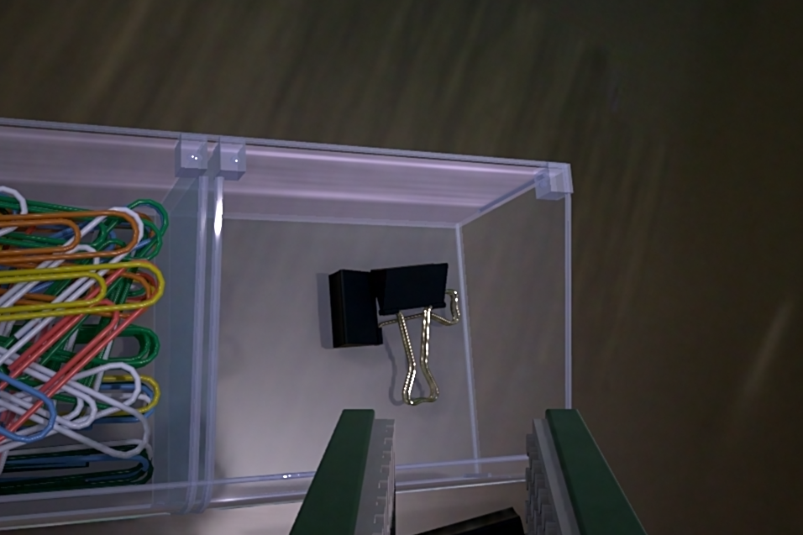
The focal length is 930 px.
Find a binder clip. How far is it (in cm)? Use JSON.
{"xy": [394, 286], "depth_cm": 23.8}
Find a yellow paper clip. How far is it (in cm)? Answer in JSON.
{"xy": [32, 315], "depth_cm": 18.5}
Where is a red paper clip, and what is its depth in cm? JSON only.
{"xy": [28, 351], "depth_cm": 18.5}
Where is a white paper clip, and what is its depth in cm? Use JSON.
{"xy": [58, 419], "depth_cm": 18.5}
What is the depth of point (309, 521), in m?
0.10
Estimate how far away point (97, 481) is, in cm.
20.1
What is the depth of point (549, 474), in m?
0.12
